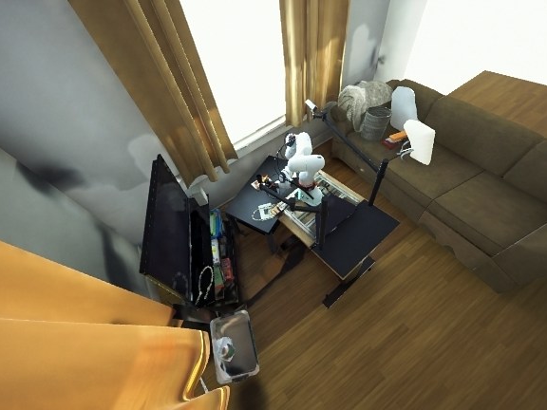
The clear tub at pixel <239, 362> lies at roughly 1.92 metres from the camera.
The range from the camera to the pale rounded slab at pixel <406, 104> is 2.42 metres.
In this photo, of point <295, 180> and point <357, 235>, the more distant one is point <295, 180>.
